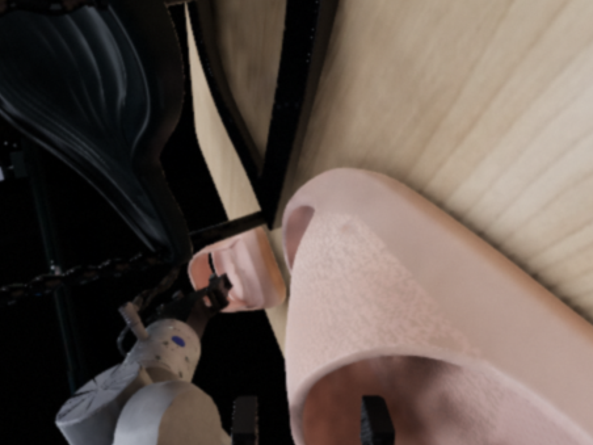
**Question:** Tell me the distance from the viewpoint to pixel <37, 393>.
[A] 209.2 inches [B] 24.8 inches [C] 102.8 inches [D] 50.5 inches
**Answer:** D

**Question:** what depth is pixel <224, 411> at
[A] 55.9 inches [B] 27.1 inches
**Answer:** A

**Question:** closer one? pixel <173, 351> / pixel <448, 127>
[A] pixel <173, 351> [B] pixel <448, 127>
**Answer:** B

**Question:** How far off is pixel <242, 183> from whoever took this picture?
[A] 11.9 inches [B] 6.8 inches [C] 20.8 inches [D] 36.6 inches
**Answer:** C

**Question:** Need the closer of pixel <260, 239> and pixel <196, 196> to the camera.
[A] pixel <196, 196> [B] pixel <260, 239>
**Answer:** B

